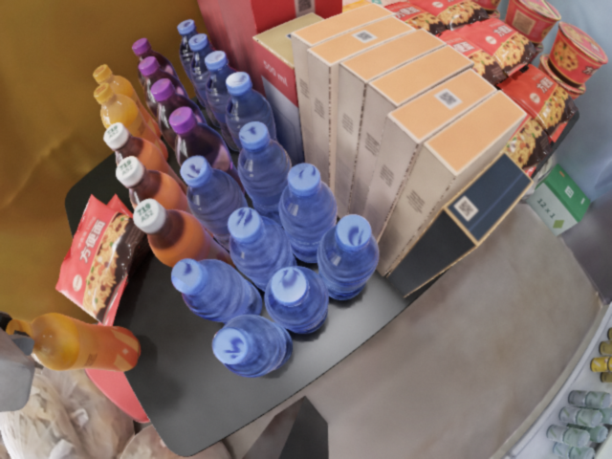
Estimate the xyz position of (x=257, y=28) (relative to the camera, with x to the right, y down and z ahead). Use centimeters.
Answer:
(-5.9, -24.5, 31.8)

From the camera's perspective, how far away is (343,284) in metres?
0.324

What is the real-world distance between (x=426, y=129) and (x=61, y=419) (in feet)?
4.144

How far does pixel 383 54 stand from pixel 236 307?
289mm

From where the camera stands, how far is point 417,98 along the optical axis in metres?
0.207

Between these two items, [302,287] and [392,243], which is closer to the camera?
[302,287]

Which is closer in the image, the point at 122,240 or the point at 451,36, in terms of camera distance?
the point at 122,240

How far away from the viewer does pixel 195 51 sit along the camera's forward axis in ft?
1.331

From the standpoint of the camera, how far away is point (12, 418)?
0.579 metres

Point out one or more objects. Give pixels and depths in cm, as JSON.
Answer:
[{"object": "juice bottle", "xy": [114, 345], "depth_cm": 31.6}, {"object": "water bottle", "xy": [229, 299], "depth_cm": 30.4}, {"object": "long carton", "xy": [390, 28], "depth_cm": 24.5}, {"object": "noodle packet", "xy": [91, 282], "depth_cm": 39.6}]

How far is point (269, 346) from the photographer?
0.276 metres

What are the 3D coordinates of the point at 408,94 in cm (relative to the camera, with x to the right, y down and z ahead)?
(7.8, -10.2, 20.9)

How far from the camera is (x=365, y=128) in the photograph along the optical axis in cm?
26.0

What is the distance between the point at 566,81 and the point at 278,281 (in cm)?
73.3

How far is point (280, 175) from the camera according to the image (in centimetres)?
36.1

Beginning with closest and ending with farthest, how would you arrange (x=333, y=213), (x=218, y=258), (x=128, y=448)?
(x=333, y=213) → (x=218, y=258) → (x=128, y=448)

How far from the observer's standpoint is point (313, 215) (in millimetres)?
320

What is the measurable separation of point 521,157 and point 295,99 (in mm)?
357
